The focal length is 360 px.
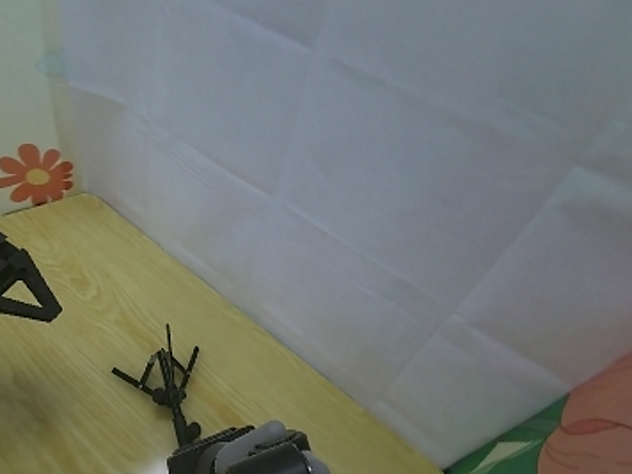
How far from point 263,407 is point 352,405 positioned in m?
0.17

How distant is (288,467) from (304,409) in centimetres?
39.4

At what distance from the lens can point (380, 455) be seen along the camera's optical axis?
1.931 feet

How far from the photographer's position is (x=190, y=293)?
28.93 inches

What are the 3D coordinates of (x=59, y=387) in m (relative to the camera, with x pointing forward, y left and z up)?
(0.504, 0.399, -0.236)

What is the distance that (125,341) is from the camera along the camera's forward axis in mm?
600

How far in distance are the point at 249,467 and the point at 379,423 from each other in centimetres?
46.0

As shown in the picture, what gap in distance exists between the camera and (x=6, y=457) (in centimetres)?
41.5

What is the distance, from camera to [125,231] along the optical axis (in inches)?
32.28

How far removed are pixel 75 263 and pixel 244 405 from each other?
45.8 cm

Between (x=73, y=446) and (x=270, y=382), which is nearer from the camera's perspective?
(x=73, y=446)

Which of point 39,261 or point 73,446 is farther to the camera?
point 39,261

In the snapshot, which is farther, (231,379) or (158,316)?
(158,316)

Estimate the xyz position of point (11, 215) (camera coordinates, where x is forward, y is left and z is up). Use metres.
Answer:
(0.747, 0.675, 0.043)

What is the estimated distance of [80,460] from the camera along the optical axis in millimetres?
440

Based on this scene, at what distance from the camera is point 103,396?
51.5 centimetres

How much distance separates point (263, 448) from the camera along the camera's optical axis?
0.30 m
